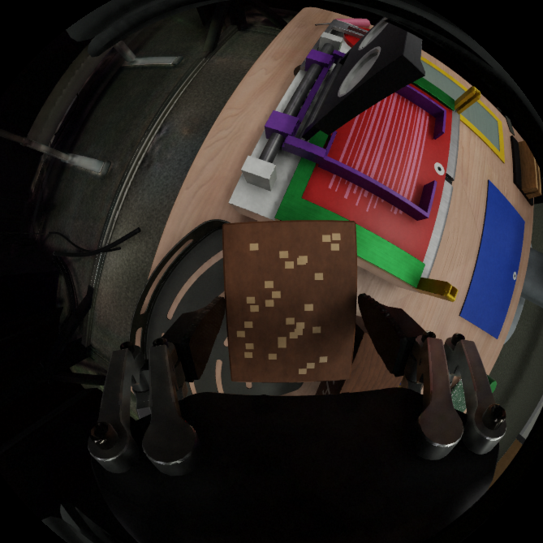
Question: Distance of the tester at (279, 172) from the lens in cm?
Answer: 19.3

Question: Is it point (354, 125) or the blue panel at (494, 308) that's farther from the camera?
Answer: blue panel at (494, 308)

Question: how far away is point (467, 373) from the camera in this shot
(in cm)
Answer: 3.9

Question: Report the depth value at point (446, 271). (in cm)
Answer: 24.0

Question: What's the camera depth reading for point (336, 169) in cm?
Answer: 16.9

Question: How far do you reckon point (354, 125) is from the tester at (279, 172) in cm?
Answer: 9.2

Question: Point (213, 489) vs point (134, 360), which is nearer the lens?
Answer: point (213, 489)

